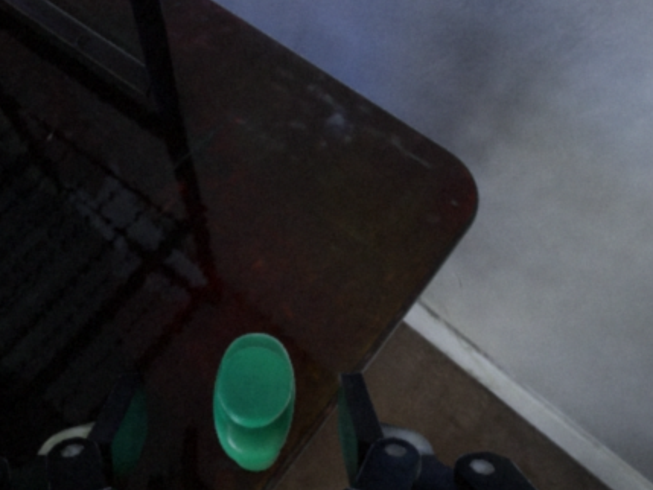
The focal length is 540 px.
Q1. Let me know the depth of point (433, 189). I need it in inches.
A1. 12.1 inches

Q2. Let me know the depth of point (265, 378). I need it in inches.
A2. 6.1 inches

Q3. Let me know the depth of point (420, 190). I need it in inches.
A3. 12.0 inches

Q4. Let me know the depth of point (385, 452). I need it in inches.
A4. 5.2 inches

